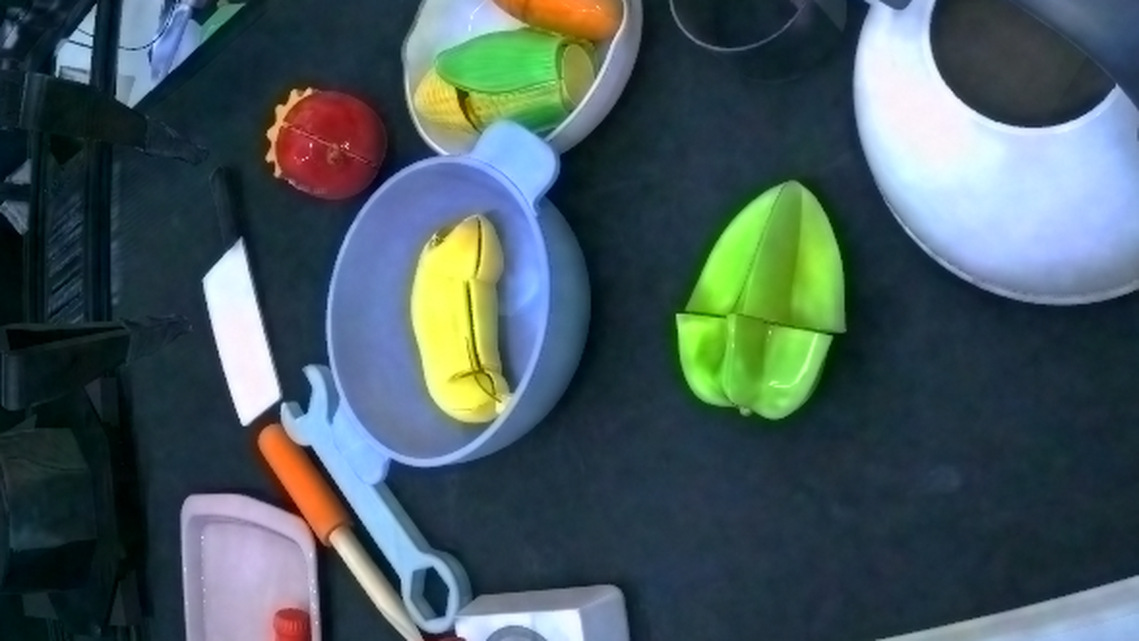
What would you say the width of the green toy located at x=754, y=363 is, in millimetres? 28 millimetres
Which is nearer to us in this shot, the white pot located at x=998, y=30 or the dark metallic round container? The white pot
